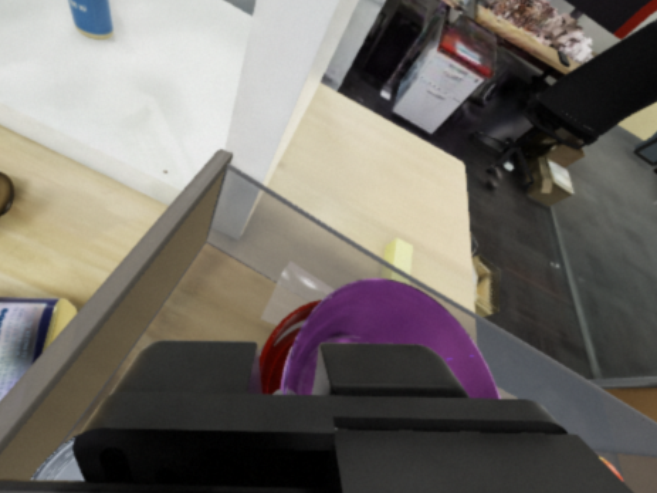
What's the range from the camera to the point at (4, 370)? ~5.3 inches
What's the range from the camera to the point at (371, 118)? ~21.8 inches
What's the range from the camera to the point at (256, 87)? ~6.5 inches
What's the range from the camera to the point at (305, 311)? ~10.0 inches
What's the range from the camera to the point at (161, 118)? ~11.2 inches
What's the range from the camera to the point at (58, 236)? ~8.6 inches
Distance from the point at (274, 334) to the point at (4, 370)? ~6.8 inches
